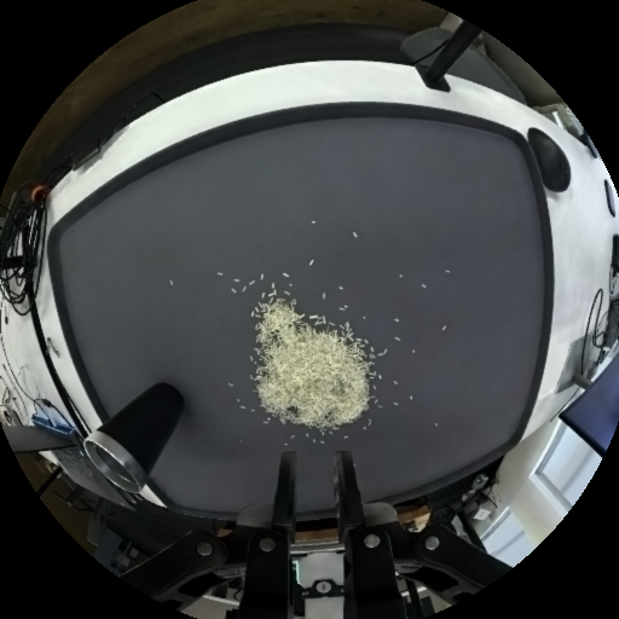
Prompt: If I wanted my jaws lined up with the black tumbler at <131, 460>, how far would I slide sideways in millimeters?
Response: 160 mm left

Prompt: Looking through the gripper camera, what's the vertical distance between the gripper's aim line and the dark grey tray at <213, 219> in millimeters?
Response: 135 mm up

Prompt: Which way, and how far, should the hand shift sideways to be centered on the dark grey tray at <213, 219> in millimeters?
Response: 104 mm left

